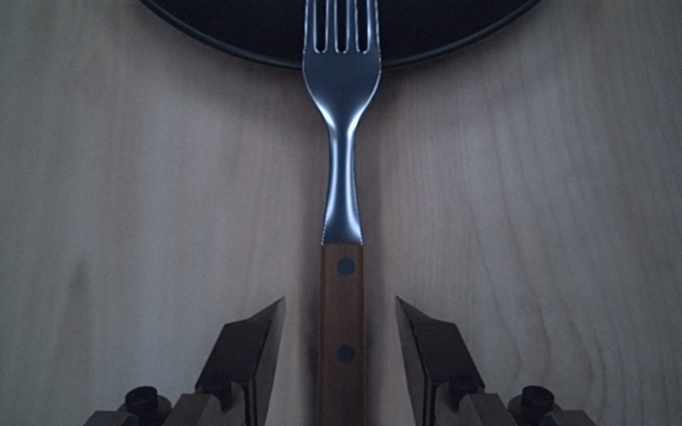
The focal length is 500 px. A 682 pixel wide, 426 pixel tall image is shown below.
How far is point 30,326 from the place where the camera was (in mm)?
179

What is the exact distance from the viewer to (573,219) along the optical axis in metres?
0.188

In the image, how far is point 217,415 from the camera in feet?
0.282

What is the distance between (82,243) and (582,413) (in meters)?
0.172

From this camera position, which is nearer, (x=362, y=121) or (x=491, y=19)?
(x=491, y=19)

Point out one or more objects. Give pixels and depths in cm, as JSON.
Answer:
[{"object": "wooden handled utensil", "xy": [342, 258], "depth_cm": 15.7}]

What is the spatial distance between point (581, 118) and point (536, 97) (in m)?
0.019

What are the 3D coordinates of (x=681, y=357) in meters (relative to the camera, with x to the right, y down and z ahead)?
(0.121, 0.051, 0.177)

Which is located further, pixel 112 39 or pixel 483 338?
pixel 112 39

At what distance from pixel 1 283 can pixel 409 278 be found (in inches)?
5.87

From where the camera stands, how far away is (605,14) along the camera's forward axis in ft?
0.679

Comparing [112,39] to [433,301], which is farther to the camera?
[112,39]

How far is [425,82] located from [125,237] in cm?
13.0

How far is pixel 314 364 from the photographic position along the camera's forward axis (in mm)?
176

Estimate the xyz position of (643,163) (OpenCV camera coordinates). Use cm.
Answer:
(11.7, -1.9, 19.3)

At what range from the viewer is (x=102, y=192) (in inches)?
7.46

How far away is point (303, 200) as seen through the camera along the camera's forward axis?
18.9cm

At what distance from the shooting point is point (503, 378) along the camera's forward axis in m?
0.175
